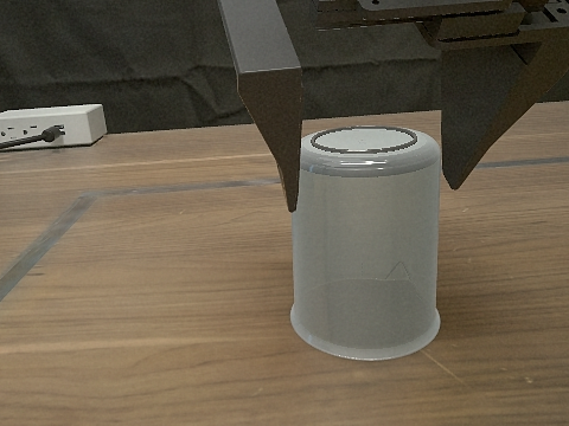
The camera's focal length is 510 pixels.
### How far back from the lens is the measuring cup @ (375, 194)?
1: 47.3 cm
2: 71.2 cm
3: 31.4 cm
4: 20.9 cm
4

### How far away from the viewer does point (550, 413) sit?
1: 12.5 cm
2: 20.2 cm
2

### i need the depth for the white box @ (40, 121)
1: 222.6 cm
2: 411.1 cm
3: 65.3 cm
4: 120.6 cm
3

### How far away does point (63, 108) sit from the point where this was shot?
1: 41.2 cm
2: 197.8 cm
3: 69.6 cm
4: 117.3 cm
3

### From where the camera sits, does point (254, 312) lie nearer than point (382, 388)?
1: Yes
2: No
2

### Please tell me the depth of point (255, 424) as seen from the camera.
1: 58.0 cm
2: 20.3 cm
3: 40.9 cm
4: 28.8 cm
2

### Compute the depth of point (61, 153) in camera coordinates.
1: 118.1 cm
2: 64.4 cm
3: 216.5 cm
2

